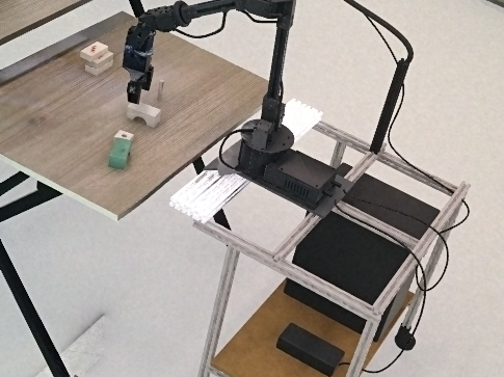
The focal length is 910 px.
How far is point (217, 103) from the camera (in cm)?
200.1
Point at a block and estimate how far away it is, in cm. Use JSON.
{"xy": [96, 49], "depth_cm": 196.4}
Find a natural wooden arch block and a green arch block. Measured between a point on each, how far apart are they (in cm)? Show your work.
Natural wooden arch block: at (147, 112), depth ≈ 185.7 cm
Green arch block: at (115, 159), depth ≈ 172.5 cm
Gap across the image ≈ 10.7 cm
Depth gap = 185.7 - 172.5 = 13.2 cm
Distance = √(gap across the image² + depth gap²) = √(10.7² + 13.2²) = 17.0 cm
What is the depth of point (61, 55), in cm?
200.3
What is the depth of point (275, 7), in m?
1.63
